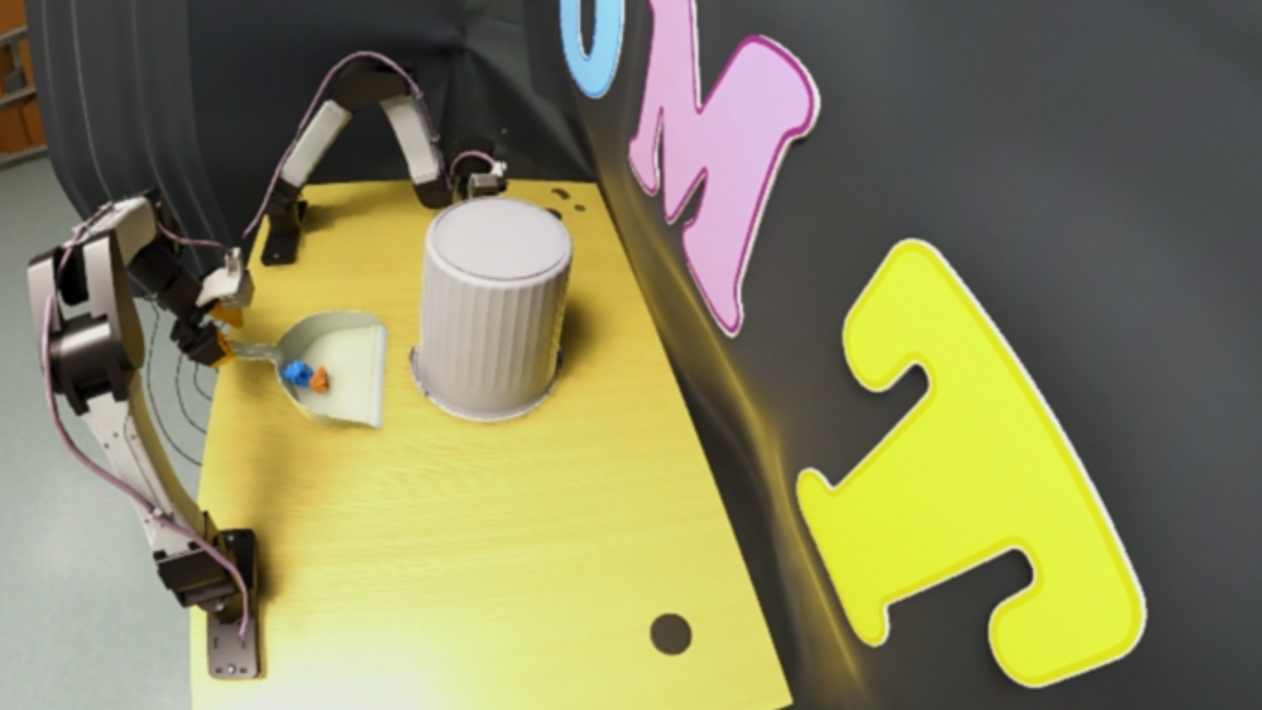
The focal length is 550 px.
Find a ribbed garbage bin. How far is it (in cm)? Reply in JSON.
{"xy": [477, 274], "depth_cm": 62.3}
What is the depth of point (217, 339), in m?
0.57
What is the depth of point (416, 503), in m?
0.71
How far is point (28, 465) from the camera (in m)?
1.06
